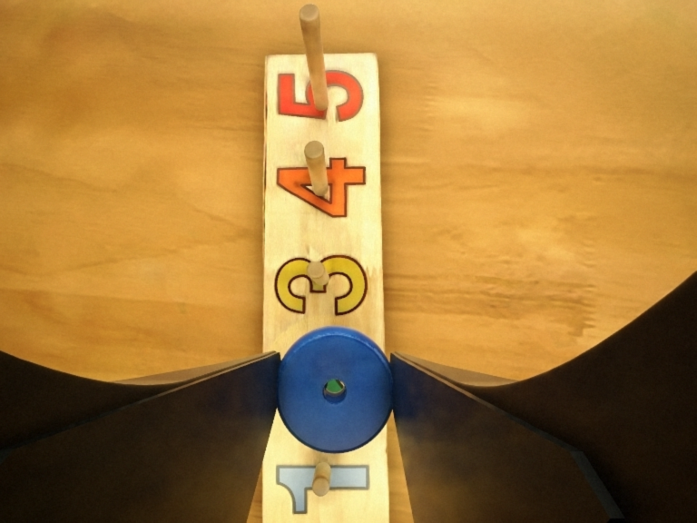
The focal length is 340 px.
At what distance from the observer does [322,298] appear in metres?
0.153

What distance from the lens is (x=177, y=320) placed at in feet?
0.541

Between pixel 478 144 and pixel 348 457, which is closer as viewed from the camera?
pixel 348 457

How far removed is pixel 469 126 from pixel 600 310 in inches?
4.28

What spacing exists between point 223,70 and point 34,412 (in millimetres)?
190

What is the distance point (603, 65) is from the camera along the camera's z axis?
6.92 inches

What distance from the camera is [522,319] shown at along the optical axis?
0.163 metres

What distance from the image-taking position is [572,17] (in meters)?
0.179

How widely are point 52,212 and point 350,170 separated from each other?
0.151 meters

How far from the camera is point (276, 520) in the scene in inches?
5.66

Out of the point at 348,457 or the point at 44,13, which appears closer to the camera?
the point at 348,457

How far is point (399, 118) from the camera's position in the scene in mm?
174

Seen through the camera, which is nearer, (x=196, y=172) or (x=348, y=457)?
(x=348, y=457)

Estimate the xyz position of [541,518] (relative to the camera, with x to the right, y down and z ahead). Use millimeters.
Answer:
(17, 23, 30)

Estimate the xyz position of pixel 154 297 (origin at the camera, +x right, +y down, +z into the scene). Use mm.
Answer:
(-94, 17, 166)

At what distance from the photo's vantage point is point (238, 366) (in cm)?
7.5

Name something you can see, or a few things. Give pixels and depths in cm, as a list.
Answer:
- wooden peg stand [335, 283]: 15.4 cm
- blue ring [318, 360]: 10.8 cm

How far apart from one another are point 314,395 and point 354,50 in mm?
168
